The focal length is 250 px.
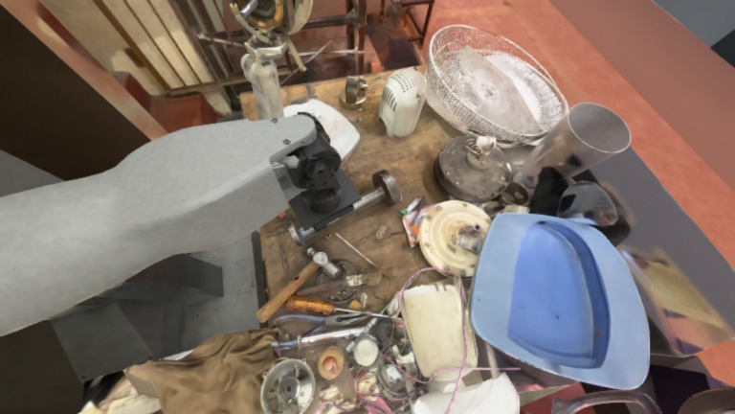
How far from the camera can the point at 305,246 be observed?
1.777ft

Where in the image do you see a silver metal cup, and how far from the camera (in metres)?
[588,126], 0.515 metres

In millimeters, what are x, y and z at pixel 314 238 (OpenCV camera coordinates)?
(-118, 69, 552)

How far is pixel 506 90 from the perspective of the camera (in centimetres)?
70.0

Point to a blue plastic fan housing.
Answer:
[558, 283]

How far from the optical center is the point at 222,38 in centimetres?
123.9

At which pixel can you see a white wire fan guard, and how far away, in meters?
(470, 87), 0.718 meters

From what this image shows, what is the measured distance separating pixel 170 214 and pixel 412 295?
13.84 inches

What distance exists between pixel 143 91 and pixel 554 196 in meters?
1.915

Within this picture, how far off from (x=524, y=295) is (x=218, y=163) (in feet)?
1.517

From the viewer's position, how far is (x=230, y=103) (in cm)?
167.8

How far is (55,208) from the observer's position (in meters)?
0.187

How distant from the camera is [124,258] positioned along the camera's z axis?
20.9cm

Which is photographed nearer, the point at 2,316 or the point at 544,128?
the point at 2,316

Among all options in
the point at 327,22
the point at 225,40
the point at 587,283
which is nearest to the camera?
the point at 587,283

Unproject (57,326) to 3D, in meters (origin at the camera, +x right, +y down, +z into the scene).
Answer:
(-0.885, 0.340, 0.708)

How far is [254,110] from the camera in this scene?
0.687 metres

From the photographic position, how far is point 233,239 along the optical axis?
0.271 metres

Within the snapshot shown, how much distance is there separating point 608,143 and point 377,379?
2.061 feet

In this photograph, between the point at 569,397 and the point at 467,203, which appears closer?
the point at 467,203
